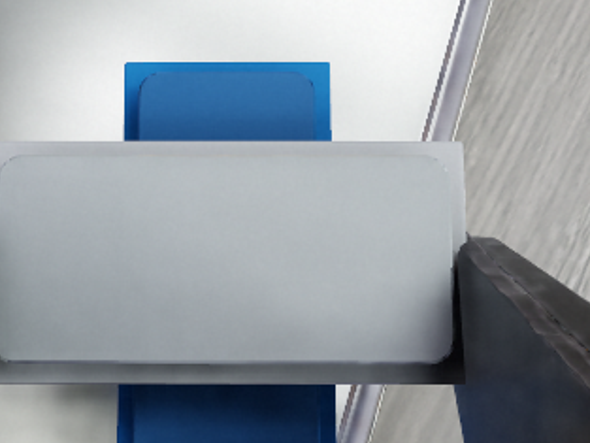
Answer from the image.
- Estimate the distance between the camera and point (x=40, y=174).
- 135 millimetres
- Estimate the distance between the camera and point (x=587, y=115).
- 236 millimetres
- Estimate the distance between the camera and point (x=98, y=394).
- 213 millimetres
